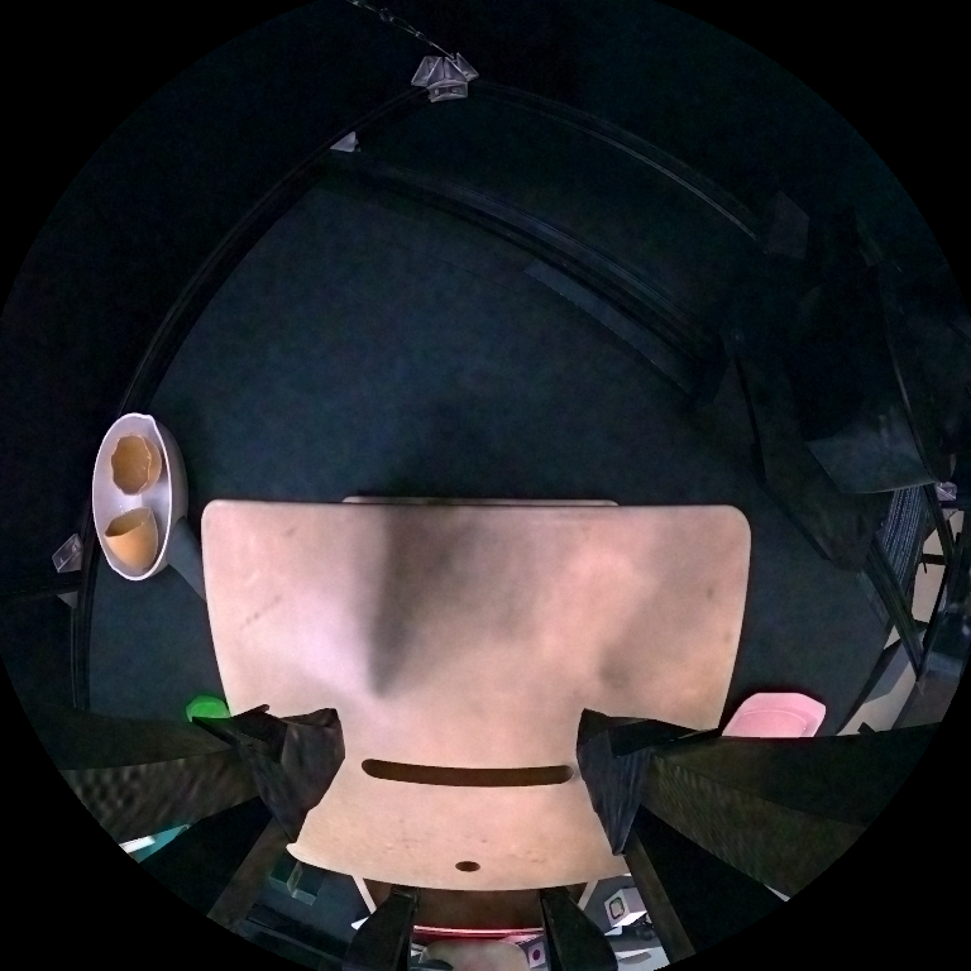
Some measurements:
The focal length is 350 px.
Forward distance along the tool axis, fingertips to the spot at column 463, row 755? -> 0.5 inches
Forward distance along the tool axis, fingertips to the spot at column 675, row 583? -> 0.5 inches
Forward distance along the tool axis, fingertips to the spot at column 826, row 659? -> 4.8 inches
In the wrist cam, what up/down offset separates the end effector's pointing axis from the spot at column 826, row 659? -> down by 3.8 inches
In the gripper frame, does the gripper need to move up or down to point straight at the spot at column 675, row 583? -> up
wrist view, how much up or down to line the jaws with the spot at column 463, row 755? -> down by 0.7 inches
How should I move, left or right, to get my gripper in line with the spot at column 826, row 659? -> right
